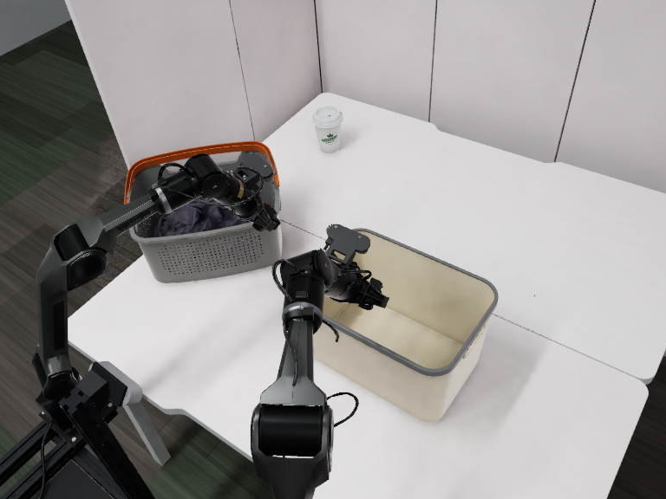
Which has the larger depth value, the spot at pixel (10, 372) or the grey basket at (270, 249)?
spot at pixel (10, 372)
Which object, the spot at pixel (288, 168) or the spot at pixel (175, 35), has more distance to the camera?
spot at pixel (288, 168)
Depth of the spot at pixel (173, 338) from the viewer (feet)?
4.6
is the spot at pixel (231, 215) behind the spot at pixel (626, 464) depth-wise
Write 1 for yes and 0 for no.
0
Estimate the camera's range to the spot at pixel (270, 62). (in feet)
6.1
